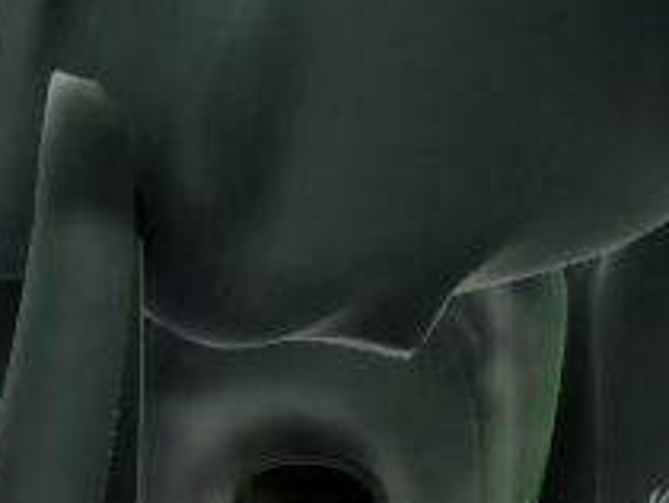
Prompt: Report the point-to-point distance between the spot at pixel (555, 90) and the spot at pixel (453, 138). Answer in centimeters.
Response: approximately 0.8 cm

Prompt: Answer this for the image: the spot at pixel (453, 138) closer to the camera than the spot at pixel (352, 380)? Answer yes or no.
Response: yes

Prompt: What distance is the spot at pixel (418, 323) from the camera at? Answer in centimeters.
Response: approximately 6.8 cm

